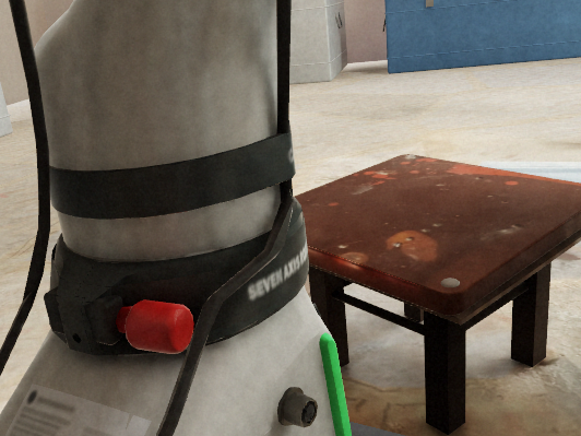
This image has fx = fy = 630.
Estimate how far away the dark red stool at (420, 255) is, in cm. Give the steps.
Physical size ≈ 31.4 cm
Edge pixels: (301, 193), (548, 322)
Size in the image = sqrt((548 - 301)^2 + (322 - 193)^2) = 279 px
Distance from the camera = focal length * physical size / size in the image = 630 * 31.4 / 279 = 70.9 cm
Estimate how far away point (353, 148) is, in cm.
178.0
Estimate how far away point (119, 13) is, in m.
0.216
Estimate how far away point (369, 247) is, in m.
0.595
